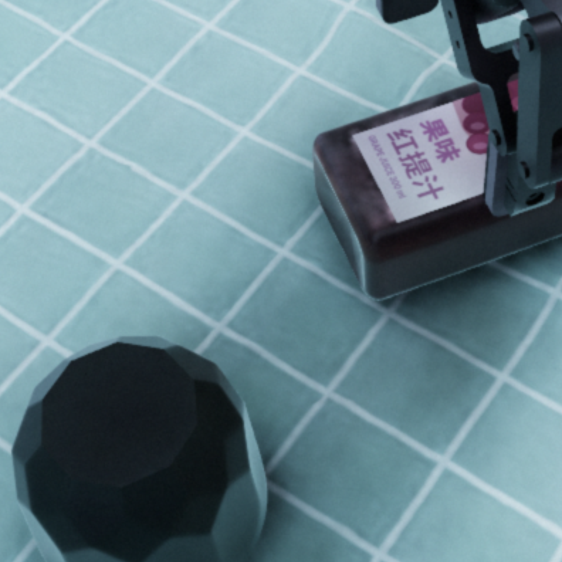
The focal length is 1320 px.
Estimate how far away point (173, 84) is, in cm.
54.8
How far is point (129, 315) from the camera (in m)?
0.48
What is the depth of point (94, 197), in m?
0.51
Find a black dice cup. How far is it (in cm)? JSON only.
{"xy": [176, 480], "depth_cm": 37.6}
